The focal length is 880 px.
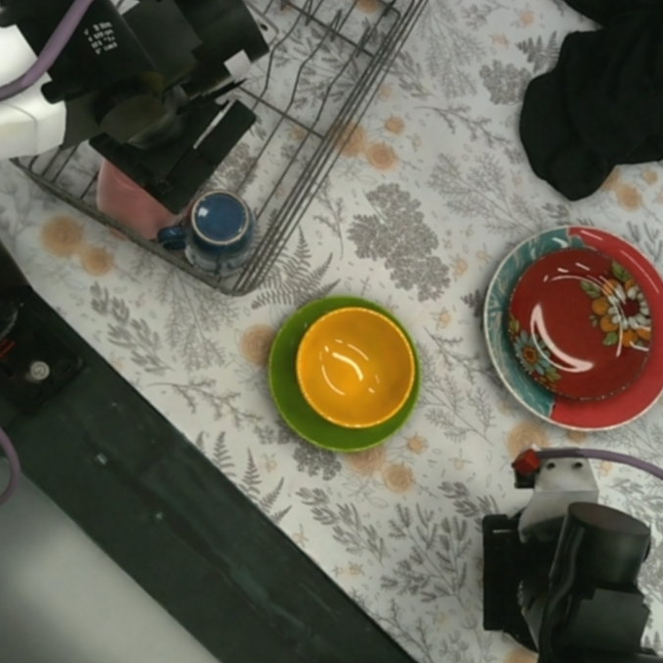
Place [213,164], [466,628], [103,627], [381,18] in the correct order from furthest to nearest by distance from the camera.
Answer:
[381,18] → [466,628] → [103,627] → [213,164]

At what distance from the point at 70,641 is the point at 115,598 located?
5.2 cm

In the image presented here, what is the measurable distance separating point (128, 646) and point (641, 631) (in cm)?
45.2

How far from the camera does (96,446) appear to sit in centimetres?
82.4

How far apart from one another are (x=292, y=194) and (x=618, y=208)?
36.7cm

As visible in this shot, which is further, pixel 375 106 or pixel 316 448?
pixel 375 106

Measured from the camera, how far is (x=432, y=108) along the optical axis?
3.118ft

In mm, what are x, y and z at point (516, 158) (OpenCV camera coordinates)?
(201, -188, 958)

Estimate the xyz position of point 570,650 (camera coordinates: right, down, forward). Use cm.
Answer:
(15.4, 20.6, 56.6)

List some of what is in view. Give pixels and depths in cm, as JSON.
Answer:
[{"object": "blue cup", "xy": [217, 218], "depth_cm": 77.4}, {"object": "dark red floral plate", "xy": [561, 322], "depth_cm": 91.3}, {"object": "dish rack", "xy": [91, 212], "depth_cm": 80.7}, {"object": "yellow-orange bowl", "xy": [345, 385], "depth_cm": 85.3}]

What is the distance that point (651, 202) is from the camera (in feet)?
3.21

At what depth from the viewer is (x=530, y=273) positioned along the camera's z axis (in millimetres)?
904

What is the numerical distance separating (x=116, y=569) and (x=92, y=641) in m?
0.07

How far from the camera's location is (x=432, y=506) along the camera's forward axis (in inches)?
34.28

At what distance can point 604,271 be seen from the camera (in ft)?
3.04

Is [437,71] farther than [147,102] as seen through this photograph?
Yes

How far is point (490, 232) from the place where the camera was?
36.86 inches

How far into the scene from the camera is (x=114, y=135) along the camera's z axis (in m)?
0.52
